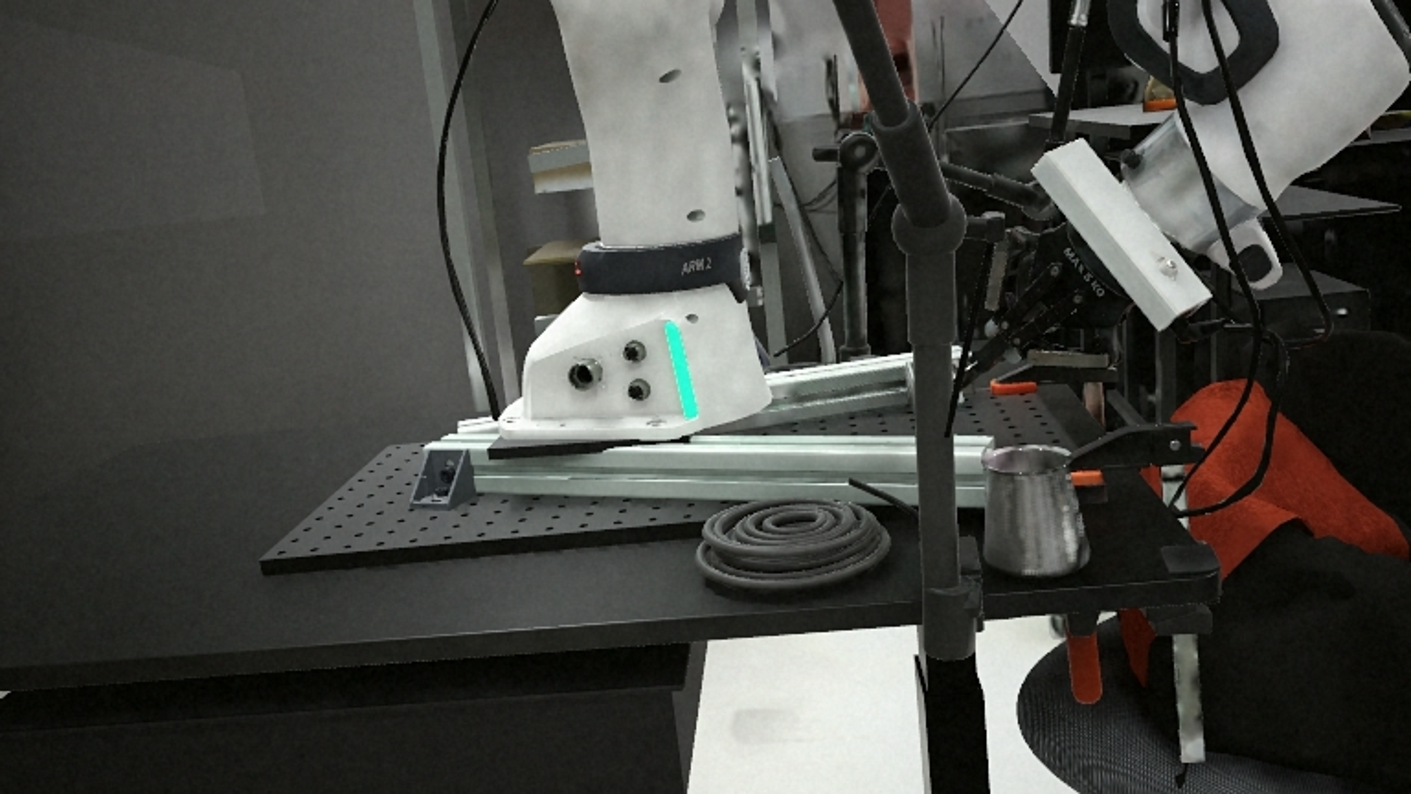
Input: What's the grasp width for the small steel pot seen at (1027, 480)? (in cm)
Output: Something like 5.5 cm.
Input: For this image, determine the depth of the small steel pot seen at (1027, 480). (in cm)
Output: Somewhere near 74.8 cm.
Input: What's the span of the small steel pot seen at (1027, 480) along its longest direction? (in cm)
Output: That's around 8.5 cm.
